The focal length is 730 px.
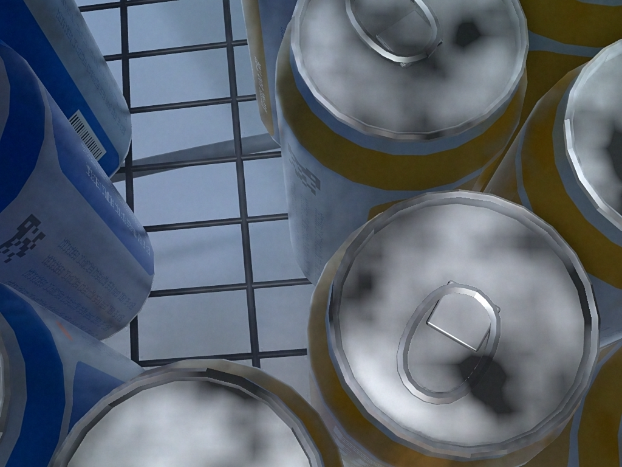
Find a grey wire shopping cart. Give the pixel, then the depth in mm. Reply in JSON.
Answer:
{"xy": [191, 157], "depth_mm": 646}

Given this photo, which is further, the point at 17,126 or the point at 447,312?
the point at 17,126

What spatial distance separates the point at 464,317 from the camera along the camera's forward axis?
14.9 cm

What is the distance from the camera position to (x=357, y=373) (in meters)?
0.148

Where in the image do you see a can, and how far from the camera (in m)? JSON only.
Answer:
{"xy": [399, 315], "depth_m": 0.151}

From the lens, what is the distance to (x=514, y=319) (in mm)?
151

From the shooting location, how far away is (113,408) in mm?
146

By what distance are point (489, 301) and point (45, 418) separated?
97mm

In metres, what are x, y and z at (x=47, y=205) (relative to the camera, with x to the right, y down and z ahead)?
(-0.070, -0.007, 0.193)

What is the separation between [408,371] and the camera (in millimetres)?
146

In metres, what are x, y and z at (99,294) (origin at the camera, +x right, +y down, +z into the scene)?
(-0.074, 0.021, 0.256)

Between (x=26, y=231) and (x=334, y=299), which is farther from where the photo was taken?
(x=26, y=231)

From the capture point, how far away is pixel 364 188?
0.588ft

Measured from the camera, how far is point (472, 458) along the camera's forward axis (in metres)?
0.145

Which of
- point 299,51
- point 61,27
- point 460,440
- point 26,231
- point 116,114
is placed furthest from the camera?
point 116,114

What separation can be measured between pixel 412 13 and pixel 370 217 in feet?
0.178

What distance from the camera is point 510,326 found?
0.494ft

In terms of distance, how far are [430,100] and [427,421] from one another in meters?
0.071

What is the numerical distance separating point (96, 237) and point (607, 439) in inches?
6.20
